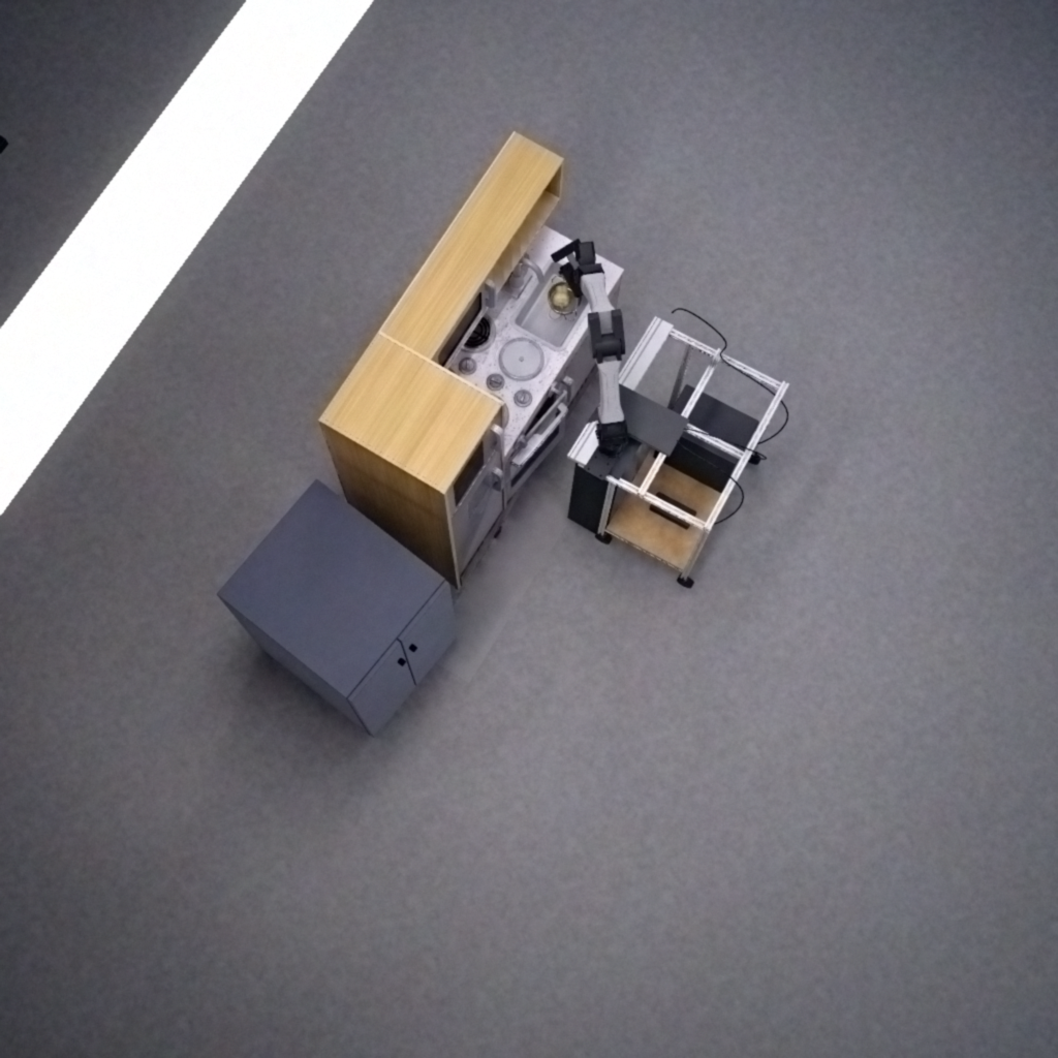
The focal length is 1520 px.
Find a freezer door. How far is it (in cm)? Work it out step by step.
Location: (494, 430)
Edges: (449, 509), (501, 427)
Size in pixels = √((501 - 449)² + (509 - 427)²) = 97 px
Actual size ≈ 26.7 cm
Distance = focal length · actual size / size in pixels = 1520 · 26.7 / 97 = 418.4 cm
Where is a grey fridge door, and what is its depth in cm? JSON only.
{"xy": [474, 506], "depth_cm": 444.2}
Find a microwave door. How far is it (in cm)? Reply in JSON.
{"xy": [486, 297], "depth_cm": 418.6}
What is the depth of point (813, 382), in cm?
512.7
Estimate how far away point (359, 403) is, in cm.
395.6
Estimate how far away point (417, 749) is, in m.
4.78
